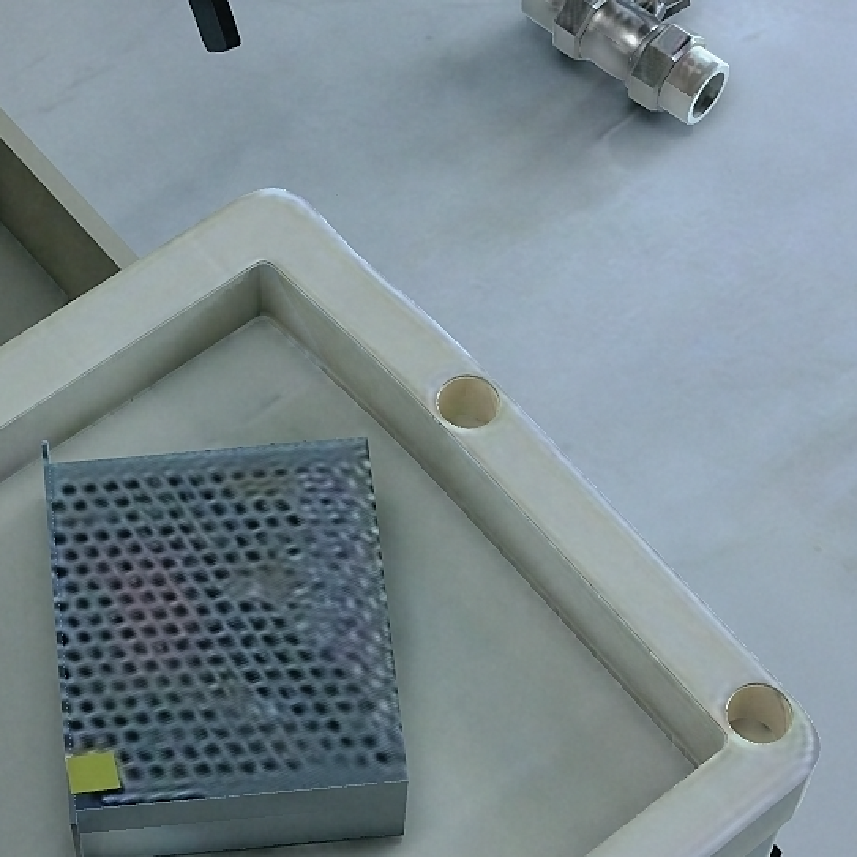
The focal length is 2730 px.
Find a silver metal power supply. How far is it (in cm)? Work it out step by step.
Position in the image: (261, 734)
Opposite edges: (212, 450), (242, 850)
Apparent size = √((242 − 212)² + (850 − 450)²) = 401 px
True size ≈ 11.3 cm
Depth = focal length × true size / apparent size = 2730 × 11.3 / 401 = 76.9 cm
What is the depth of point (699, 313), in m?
1.198
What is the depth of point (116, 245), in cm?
98.0
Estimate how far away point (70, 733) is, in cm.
73.4
